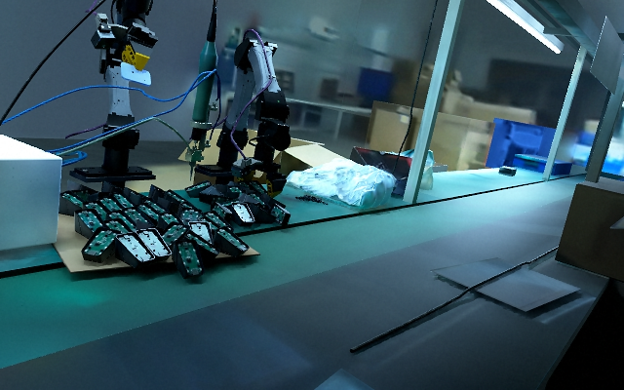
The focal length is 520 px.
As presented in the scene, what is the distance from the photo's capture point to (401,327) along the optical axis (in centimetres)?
82.6

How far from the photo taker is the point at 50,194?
862 mm

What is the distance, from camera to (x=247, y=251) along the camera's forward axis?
103.1cm

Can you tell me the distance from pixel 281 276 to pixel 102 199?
412mm

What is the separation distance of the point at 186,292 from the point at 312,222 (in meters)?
0.59

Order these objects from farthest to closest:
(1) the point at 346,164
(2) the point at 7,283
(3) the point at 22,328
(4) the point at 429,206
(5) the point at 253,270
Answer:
(4) the point at 429,206, (1) the point at 346,164, (5) the point at 253,270, (2) the point at 7,283, (3) the point at 22,328

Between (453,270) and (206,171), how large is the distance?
0.86 m

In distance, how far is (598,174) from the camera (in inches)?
58.58

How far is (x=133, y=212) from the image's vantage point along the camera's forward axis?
1.03m

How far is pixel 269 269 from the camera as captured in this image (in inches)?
39.06

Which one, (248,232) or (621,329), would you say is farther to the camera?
(621,329)

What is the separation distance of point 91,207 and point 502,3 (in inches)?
96.32

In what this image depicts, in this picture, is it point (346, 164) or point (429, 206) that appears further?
point (429, 206)

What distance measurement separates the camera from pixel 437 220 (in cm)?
168.9

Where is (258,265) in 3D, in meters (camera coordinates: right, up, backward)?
(-0.103, -0.137, -1.002)

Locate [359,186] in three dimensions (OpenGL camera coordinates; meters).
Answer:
(0.148, 0.026, -1.625)

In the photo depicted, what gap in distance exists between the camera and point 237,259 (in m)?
1.01

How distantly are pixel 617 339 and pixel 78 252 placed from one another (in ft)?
4.38

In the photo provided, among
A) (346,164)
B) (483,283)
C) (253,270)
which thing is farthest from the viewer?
(346,164)

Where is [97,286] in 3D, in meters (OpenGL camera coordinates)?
(-0.328, -0.140, -0.794)

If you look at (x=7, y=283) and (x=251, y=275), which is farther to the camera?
(x=251, y=275)

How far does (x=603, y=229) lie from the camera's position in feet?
4.45

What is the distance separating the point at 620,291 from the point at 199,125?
1.16 m
